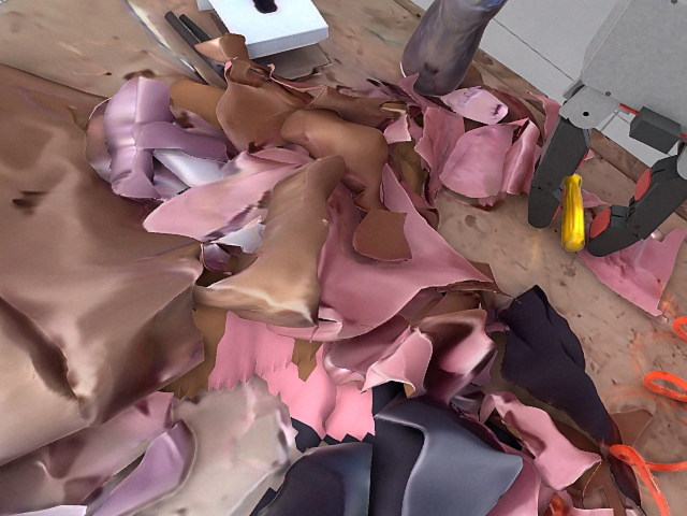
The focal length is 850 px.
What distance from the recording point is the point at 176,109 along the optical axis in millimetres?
850

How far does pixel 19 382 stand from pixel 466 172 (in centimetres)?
54.2

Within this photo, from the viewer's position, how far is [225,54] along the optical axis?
86.9 cm

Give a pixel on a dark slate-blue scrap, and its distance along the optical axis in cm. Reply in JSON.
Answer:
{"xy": [476, 467], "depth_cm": 69.1}

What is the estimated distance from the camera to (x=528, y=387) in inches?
31.96

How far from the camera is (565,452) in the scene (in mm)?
755

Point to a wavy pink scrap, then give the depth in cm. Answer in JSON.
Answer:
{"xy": [529, 421], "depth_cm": 76.8}

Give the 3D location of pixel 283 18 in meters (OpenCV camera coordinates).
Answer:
(-0.066, -0.266, 0.945)

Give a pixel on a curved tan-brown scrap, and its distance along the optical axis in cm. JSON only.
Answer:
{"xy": [281, 255], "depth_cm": 69.6}

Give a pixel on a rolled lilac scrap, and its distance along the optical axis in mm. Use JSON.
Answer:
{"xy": [152, 127], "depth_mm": 784}

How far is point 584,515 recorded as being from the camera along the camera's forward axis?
0.77m

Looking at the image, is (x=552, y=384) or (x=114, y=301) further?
(x=552, y=384)

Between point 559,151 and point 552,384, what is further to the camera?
point 559,151

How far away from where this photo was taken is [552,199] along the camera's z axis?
3.005ft

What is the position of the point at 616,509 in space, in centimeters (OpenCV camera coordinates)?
(25.5, 23.4, 79.4)

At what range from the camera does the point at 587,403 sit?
817 millimetres

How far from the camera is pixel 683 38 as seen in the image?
29.62 inches

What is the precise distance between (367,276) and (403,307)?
0.04 m

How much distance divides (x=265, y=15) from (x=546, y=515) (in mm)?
593

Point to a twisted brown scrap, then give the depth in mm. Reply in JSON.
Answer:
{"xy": [346, 137], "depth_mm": 840}

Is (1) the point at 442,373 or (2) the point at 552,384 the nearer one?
(1) the point at 442,373

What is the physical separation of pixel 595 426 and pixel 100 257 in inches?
18.95
